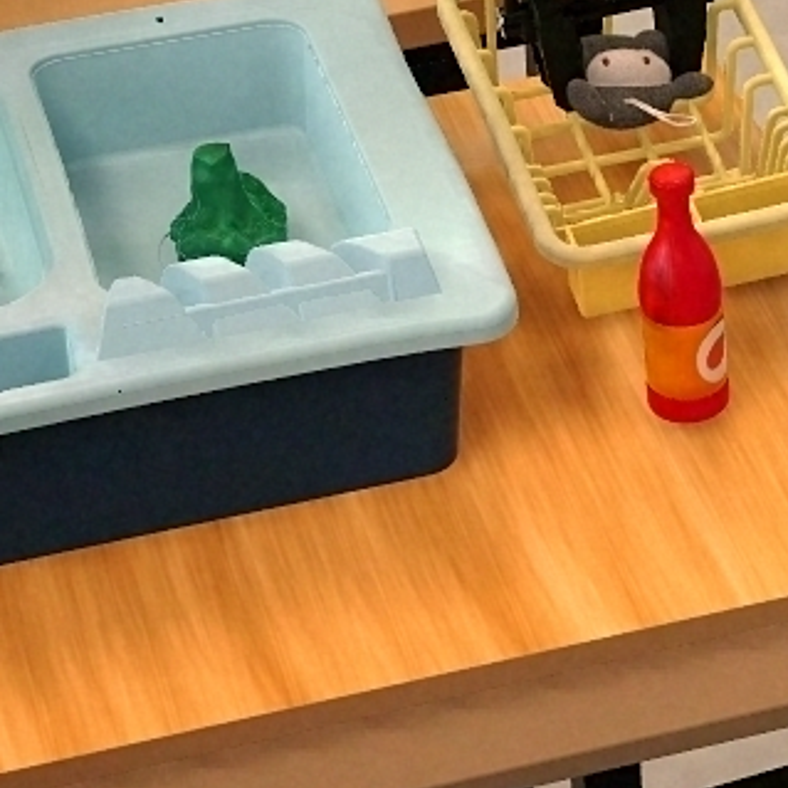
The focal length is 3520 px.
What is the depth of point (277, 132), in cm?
151.7
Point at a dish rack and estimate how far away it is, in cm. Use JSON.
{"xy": [754, 245], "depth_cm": 145.4}
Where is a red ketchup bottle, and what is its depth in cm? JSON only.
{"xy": [690, 317], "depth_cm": 136.6}
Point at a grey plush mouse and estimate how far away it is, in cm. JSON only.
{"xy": [608, 85], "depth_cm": 150.7}
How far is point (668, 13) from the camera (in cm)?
150.6
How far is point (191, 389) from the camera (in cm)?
129.4
